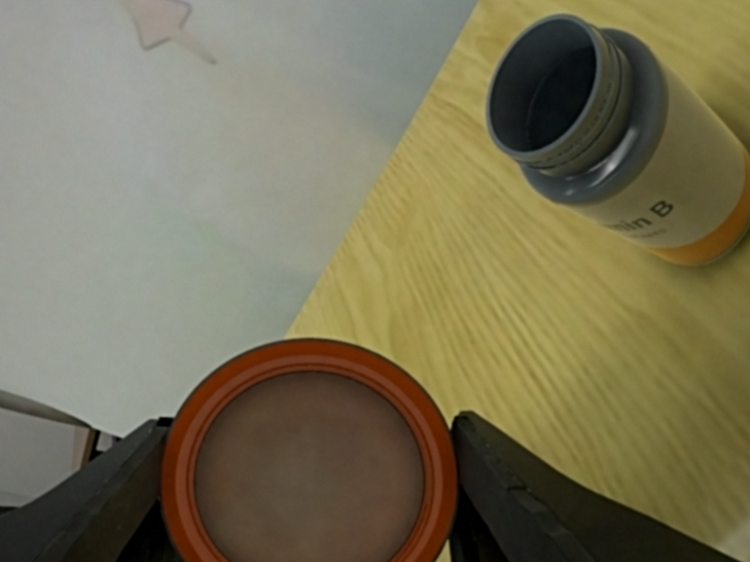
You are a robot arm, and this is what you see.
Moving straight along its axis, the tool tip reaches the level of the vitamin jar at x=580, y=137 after 1.4 in.
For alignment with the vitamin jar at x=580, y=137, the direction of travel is right.
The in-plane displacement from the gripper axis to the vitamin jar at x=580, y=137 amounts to 2.3 in to the right and 2.0 in up.
